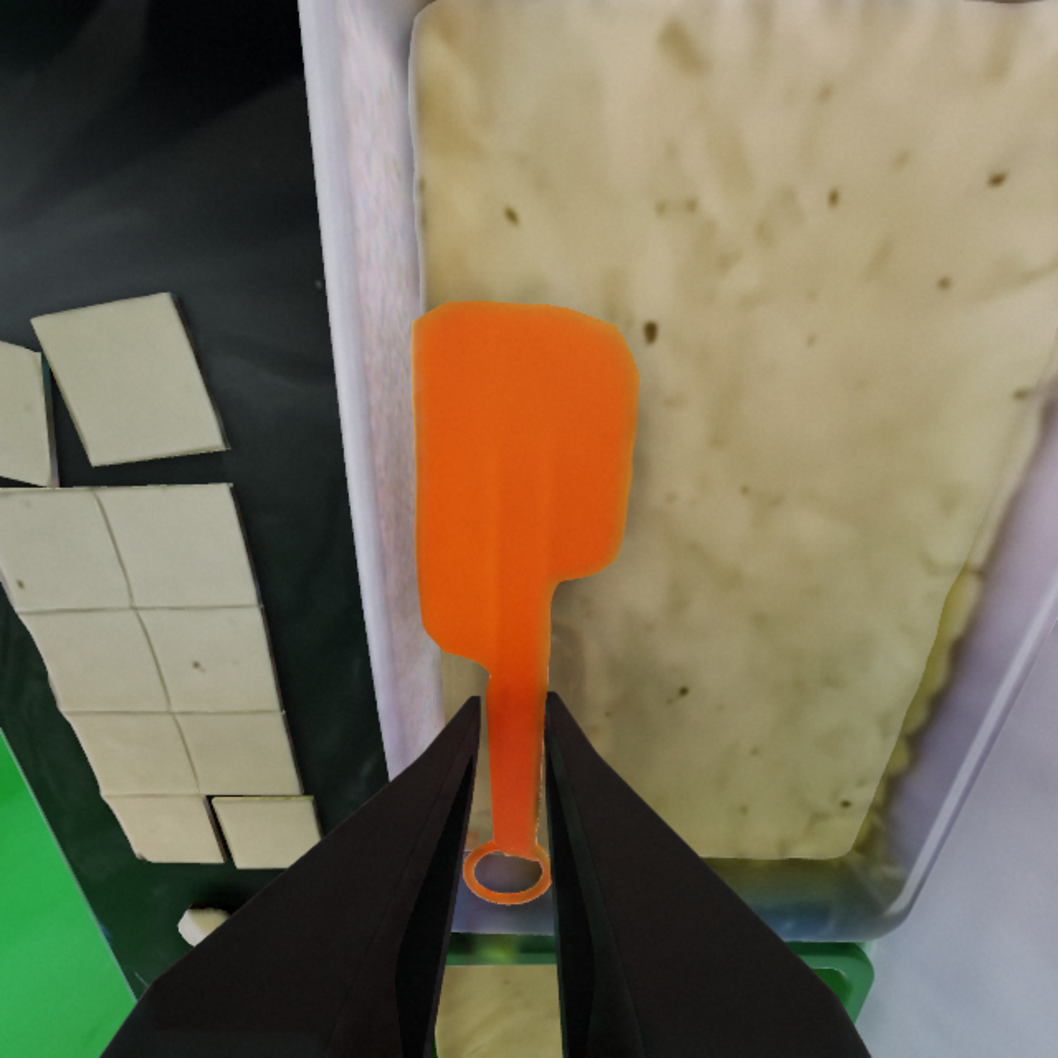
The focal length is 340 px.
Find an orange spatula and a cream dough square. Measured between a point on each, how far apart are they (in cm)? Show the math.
Orange spatula: at (567, 402), depth ≈ 7.7 cm
Cream dough square: at (233, 769), depth ≈ 17.0 cm
Offset in the image plane ≈ 21.7 cm
Depth offset = 17.0 - 7.7 = 9.3 cm
Distance = sqrt(offset in the image plane^2 + depth offset^2) = sqrt(21.7^2 + 9.3^2) = 23.6 cm
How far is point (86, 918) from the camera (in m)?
0.586
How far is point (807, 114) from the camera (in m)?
0.087
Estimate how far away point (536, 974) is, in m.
0.190
